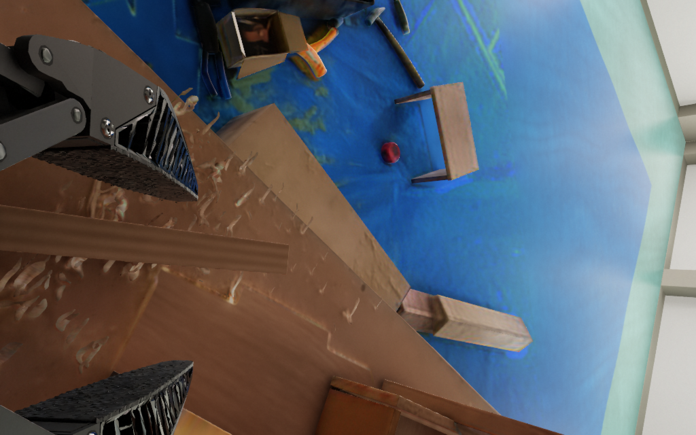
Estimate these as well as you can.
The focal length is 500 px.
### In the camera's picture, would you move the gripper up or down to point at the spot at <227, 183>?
Needs to go up.

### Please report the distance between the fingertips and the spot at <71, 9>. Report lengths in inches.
Approximately 10.6 inches.

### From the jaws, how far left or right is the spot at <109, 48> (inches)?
Just about 5.4 inches to the left.

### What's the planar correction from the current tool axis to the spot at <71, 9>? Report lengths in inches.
Go 6.1 inches to the left and 7.6 inches up.

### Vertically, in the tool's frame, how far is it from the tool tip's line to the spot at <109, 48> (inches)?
Nudge it 6.8 inches up.

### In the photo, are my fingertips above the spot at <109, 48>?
No.

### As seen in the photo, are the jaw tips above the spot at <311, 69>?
No.

